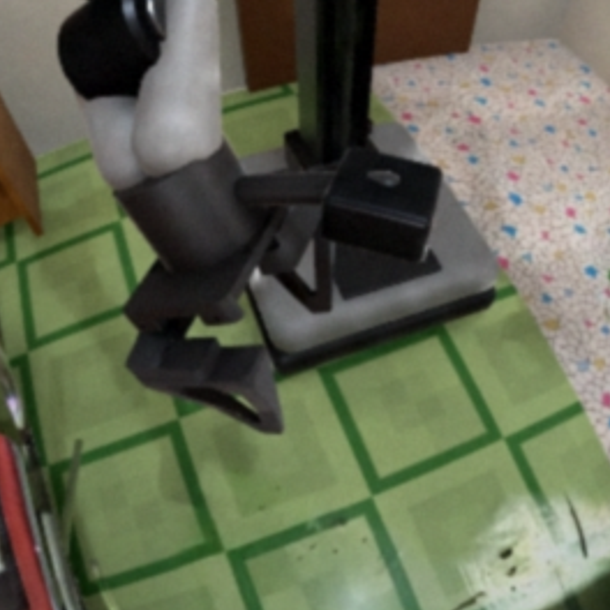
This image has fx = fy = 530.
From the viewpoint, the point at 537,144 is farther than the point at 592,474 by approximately fifty centimetres.
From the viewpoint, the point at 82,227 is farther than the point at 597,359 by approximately twenty centimetres.
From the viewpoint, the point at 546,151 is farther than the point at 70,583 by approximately ninety-three centimetres.
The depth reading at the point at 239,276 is twenty-one centimetres.
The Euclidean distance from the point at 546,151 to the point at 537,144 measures four centimetres.
